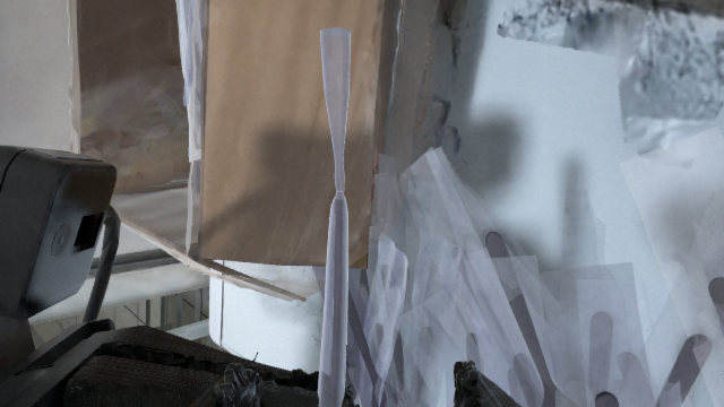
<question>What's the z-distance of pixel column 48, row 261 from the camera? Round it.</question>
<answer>13 cm</answer>
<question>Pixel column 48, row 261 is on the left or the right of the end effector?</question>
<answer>Left</answer>
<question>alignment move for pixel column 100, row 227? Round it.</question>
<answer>Left: 8 cm; up: 0 cm</answer>
